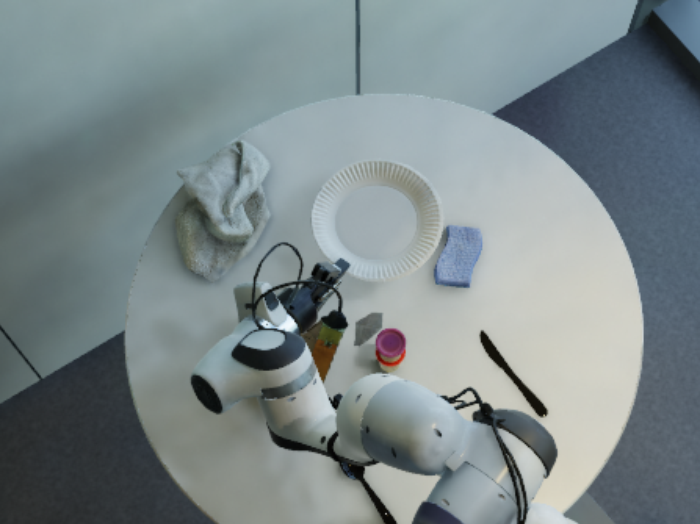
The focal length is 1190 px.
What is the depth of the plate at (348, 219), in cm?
201.3
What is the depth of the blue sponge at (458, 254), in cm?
228.2
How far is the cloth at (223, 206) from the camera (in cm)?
220.7
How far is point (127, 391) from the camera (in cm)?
310.8
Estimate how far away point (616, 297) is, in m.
2.162
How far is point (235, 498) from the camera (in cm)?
194.6
